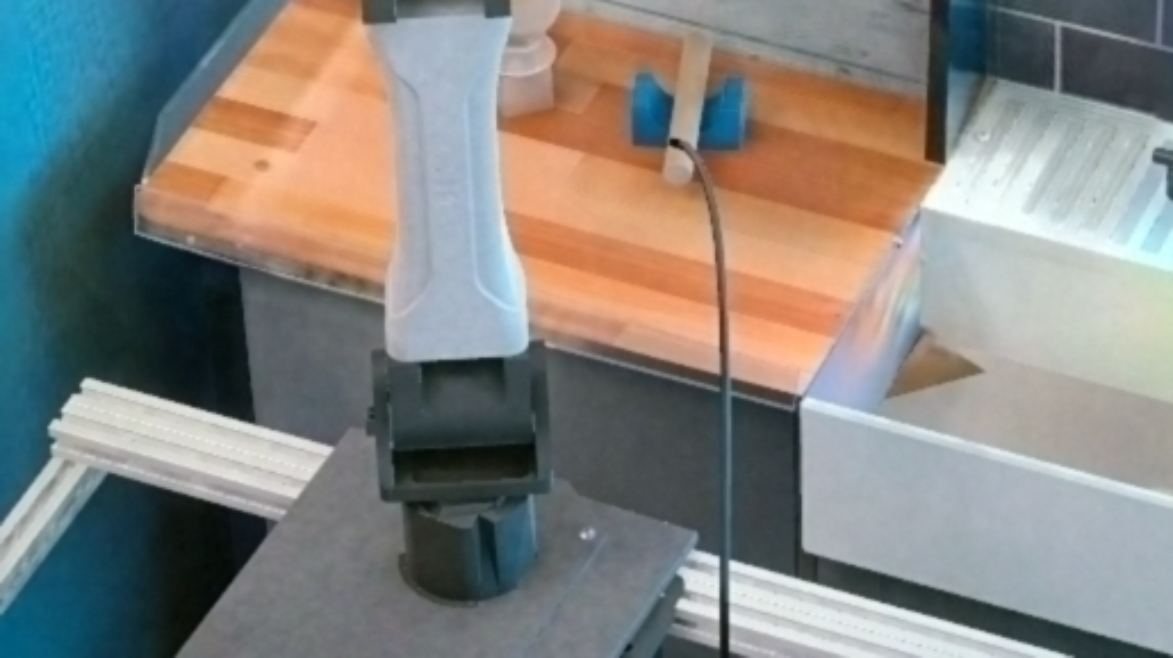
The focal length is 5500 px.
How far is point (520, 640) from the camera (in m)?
2.592
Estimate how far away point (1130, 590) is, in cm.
281.2
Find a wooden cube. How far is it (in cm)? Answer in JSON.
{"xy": [540, 92], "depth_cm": 300.5}
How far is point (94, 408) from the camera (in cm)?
273.9
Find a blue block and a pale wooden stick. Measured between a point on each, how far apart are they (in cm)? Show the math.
Blue block: at (720, 117), depth ≈ 296.9 cm
Pale wooden stick: at (691, 108), depth ≈ 297.2 cm
Gap in the image plane ≈ 1.7 cm
Depth gap = 297.2 - 296.9 = 0.3 cm
Total distance = √(gap in the image plane² + depth gap²) = √(1.7² + 0.3²) = 1.7 cm
